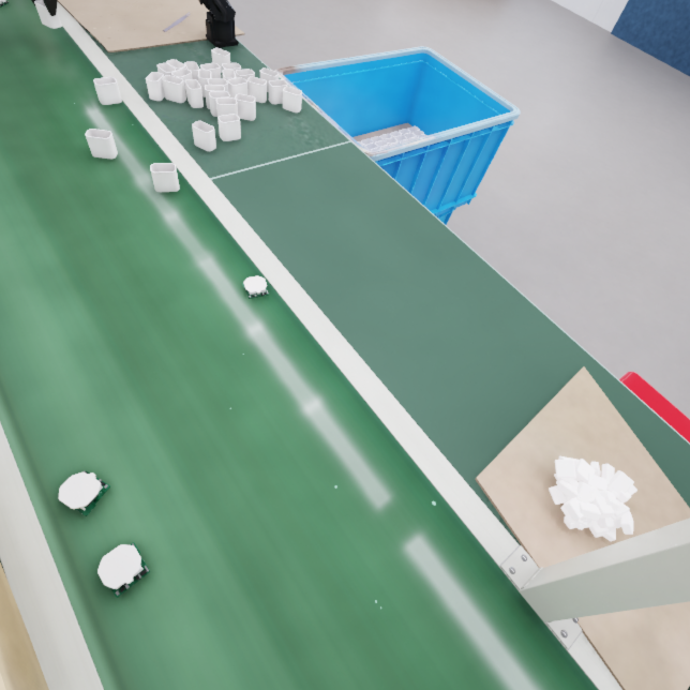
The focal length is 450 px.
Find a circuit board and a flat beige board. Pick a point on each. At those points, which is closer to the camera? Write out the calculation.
Circuit board: at (75, 493), depth ≈ 49.1 cm
Flat beige board: at (107, 11), depth ≈ 118.5 cm
Comparison: 49.1 < 118.5
Closer to the camera: circuit board
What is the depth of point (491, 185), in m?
2.382
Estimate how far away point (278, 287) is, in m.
0.735
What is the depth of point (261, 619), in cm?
46.9
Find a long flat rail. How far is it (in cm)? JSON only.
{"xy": [296, 296], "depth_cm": 73.1}
